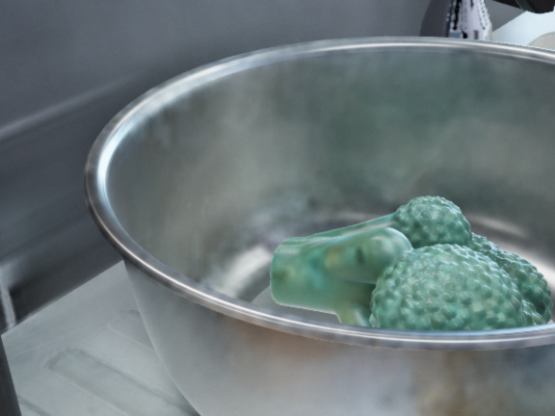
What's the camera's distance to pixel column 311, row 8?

25 cm

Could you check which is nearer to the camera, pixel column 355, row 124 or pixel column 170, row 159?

pixel column 170, row 159

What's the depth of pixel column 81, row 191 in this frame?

19 cm

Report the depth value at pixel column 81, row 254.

20 cm

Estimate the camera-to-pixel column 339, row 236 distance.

16 cm

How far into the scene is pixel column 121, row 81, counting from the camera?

19 cm

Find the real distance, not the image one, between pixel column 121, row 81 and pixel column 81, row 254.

4 cm

